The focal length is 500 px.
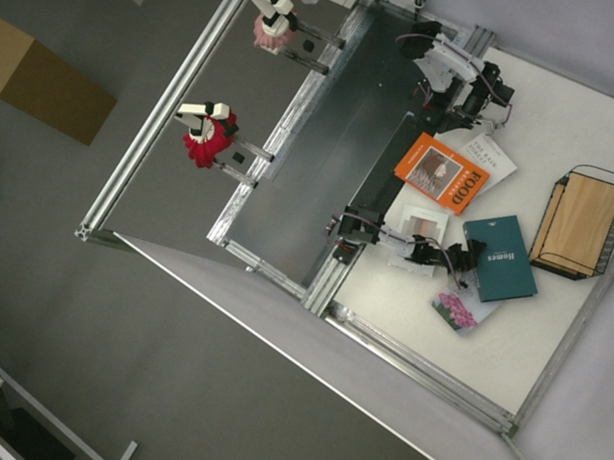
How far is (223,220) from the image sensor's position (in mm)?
1993

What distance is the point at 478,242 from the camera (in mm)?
1669

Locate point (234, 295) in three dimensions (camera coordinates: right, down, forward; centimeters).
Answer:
(-17.2, 15.4, 117.8)

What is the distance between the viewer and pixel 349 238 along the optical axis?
149.7 centimetres

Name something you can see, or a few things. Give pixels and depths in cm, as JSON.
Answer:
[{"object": "orange book", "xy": [451, 177], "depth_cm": 175.7}, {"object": "black wire shelf", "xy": [571, 230], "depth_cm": 157.1}, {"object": "dark teal book", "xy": [493, 272], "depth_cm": 167.5}]

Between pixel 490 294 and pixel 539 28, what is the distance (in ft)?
3.046

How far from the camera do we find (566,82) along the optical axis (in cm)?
181.6

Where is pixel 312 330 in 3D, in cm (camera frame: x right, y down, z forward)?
(1.6, 28.3, 141.4)

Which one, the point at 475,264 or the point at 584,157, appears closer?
the point at 475,264

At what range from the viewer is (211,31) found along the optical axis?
994mm

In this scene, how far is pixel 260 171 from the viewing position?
1998 mm

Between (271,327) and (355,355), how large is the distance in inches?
18.51

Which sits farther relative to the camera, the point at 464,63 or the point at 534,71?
the point at 534,71

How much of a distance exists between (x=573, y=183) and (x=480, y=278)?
0.405 m

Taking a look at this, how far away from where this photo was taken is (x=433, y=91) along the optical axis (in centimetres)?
177.4

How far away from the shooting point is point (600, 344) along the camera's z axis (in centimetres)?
148.1

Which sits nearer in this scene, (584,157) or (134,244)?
(134,244)

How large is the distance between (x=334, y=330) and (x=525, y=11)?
4.115 ft
